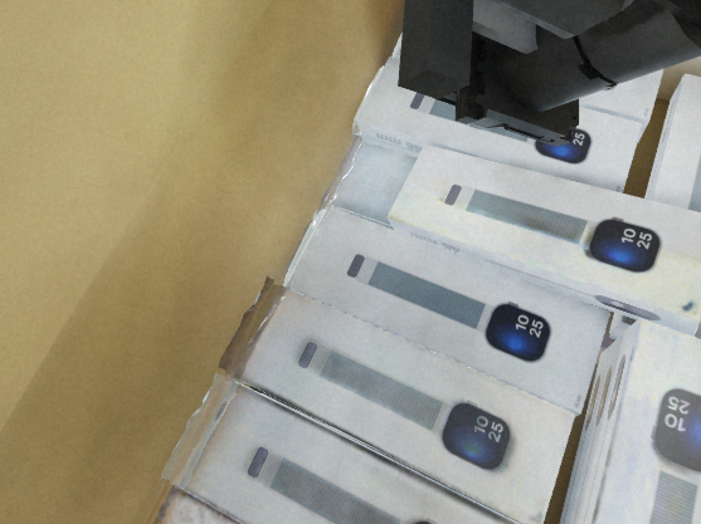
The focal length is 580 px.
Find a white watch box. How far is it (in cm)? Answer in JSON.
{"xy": [353, 362], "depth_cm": 42.2}
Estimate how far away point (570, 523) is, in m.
0.386
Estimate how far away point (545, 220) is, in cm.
42.8
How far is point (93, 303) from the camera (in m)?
0.291
